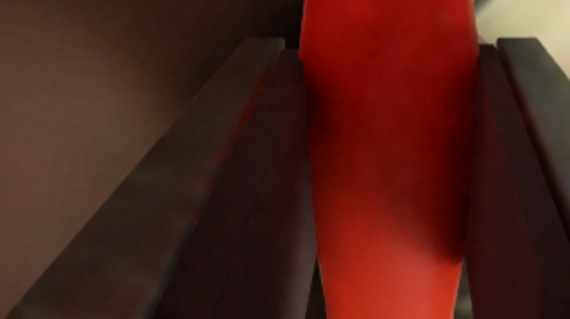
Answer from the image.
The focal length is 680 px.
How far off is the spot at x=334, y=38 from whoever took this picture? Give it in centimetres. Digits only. 6.1
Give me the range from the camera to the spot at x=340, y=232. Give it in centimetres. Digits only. 7.1
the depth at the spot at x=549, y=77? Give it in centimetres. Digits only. 5.6
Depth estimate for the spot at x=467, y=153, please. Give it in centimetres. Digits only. 6.5
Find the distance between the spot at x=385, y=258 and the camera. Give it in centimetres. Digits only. 7.0
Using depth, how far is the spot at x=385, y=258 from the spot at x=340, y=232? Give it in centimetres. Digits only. 0.5
